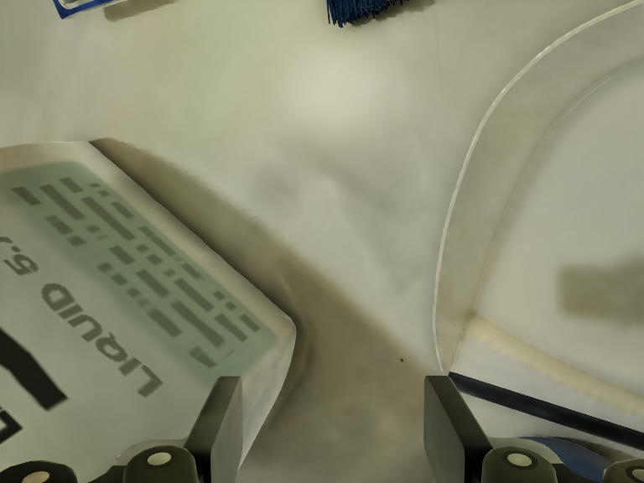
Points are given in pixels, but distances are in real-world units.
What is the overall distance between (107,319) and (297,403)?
0.469 feet

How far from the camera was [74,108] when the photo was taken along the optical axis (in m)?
0.338

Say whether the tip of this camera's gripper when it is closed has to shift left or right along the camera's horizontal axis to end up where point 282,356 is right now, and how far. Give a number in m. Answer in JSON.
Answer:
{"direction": "left", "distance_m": 0.024}

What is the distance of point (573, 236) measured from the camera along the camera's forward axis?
23.5 cm

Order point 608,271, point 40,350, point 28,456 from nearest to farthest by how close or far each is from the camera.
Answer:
point 28,456 → point 40,350 → point 608,271

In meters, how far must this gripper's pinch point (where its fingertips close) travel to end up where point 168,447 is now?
0.055

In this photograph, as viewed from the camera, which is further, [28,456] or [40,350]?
[40,350]

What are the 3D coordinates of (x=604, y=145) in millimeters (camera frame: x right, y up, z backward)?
(119, 40, -220)

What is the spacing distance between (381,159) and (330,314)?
3.70 inches

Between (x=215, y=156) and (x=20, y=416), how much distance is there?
0.562 feet

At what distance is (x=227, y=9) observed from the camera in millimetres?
276

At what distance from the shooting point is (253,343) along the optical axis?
0.881 feet

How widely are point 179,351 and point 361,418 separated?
0.419 feet

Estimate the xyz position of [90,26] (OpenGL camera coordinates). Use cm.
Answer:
(-13.9, 12.9, -31.5)

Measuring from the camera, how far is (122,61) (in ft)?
1.026

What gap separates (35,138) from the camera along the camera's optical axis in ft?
1.179

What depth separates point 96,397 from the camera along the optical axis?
0.198m

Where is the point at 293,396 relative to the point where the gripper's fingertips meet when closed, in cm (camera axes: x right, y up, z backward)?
(-2.1, -5.3, -19.0)

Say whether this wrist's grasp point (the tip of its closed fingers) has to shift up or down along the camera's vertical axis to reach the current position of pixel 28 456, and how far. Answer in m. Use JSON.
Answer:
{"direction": "down", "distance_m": 0.026}

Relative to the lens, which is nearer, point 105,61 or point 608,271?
point 608,271

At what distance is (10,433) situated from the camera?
0.563 feet

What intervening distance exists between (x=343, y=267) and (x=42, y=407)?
0.158 meters

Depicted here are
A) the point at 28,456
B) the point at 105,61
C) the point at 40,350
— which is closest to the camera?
the point at 28,456

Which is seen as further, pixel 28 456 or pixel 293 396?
pixel 293 396

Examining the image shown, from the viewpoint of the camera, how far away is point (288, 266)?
303 millimetres

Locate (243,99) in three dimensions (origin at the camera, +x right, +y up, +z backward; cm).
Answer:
(-4.3, 7.8, -28.6)

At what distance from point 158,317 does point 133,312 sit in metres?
0.012
